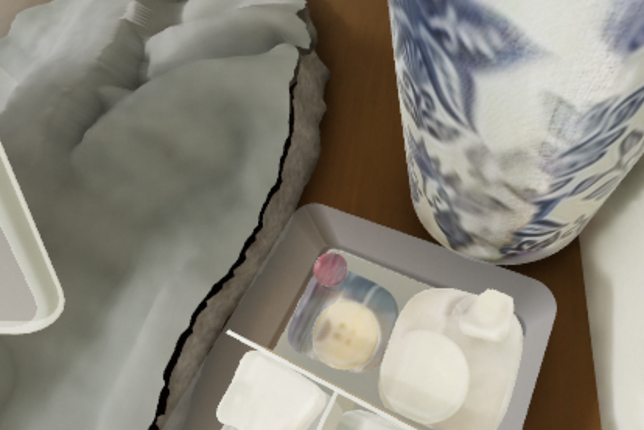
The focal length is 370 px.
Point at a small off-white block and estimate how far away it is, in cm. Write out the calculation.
Pixel: (497, 321)
Edge pixels: (481, 338), (493, 290)
Span in the image = √((493 − 481)² + (338 − 290)²) = 49 px
Real span ≈ 1.6 cm
Distance from the camera = focal length × real span / span in the image = 370 × 1.6 / 49 = 12.1 cm
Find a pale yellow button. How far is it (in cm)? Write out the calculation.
Pixel: (352, 343)
Edge pixels: (345, 300), (345, 368)
Span in the image = 368 − 300 = 68 px
Real span ≈ 2.5 cm
Distance from the camera = focal length × real span / span in the image = 370 × 2.5 / 68 = 13.6 cm
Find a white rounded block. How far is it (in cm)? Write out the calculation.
Pixel: (280, 405)
Edge pixels: (233, 380), (306, 428)
Span in the image = √((306 − 233)² + (428 − 380)²) = 87 px
Real span ≈ 2.8 cm
Distance from the camera = focal length × real span / span in the image = 370 × 2.8 / 87 = 11.9 cm
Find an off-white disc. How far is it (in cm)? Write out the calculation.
Pixel: (430, 382)
Edge pixels: (425, 330), (425, 423)
Span in the image = 423 − 330 = 93 px
Real span ≈ 2.8 cm
Distance from the camera = focal length × real span / span in the image = 370 × 2.8 / 93 = 11.1 cm
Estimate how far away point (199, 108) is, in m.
0.170
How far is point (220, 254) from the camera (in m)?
0.147
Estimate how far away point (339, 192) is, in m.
0.178
